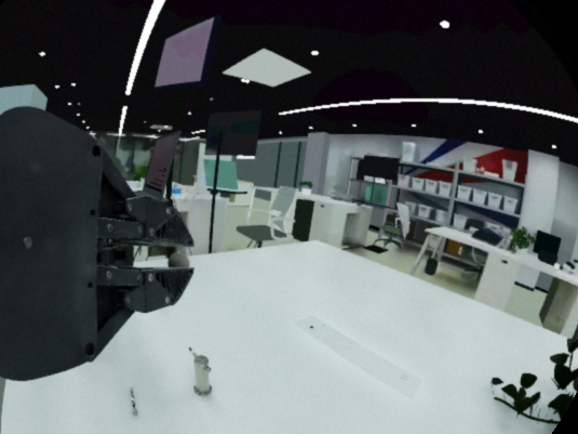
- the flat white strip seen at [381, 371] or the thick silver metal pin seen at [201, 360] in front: thick silver metal pin
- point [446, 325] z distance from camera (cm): 51
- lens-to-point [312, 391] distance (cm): 30
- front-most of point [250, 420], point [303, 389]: point [250, 420]
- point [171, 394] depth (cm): 24
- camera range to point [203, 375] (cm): 25
